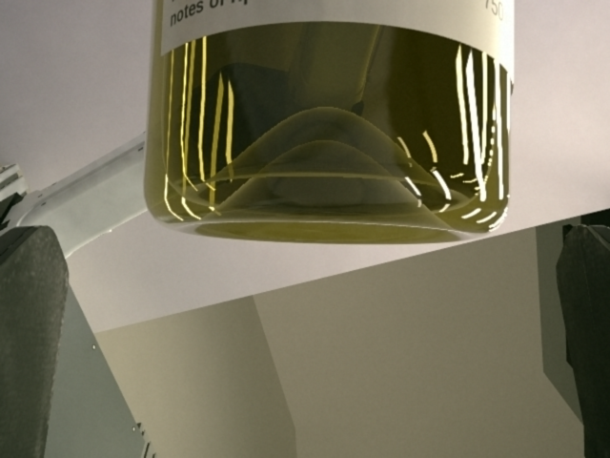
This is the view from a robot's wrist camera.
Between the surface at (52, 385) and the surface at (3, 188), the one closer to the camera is the surface at (52, 385).
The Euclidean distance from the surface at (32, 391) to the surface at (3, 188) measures 29.5 in.
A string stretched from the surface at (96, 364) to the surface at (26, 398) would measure 33.7 in.
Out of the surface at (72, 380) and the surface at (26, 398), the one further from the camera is the surface at (72, 380).
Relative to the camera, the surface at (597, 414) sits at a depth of 3.3 in.
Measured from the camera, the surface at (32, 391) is 3.2 in away.
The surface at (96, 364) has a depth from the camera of 33.7 in.
